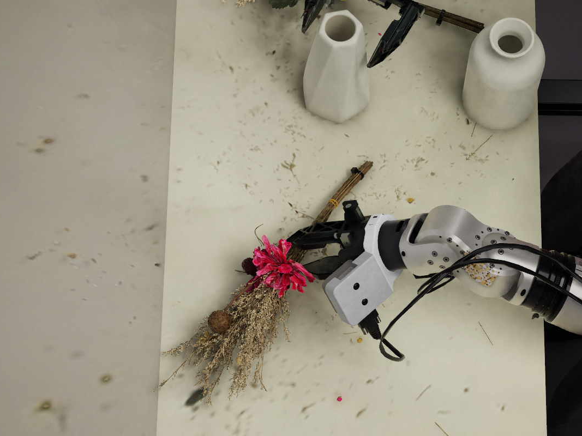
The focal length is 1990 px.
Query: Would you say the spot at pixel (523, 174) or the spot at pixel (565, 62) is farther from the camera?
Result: the spot at pixel (565, 62)
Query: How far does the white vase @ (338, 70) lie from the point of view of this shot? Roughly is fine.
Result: ~201 centimetres
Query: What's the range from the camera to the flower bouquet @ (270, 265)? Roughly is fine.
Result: ~197 centimetres
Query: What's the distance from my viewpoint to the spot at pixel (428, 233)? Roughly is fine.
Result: ~187 centimetres
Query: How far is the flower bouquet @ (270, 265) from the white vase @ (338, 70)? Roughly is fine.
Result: ~21 centimetres
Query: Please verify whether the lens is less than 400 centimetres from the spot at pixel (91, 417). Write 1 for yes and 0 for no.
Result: 1
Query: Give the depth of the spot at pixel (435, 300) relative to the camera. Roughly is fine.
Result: ~202 centimetres
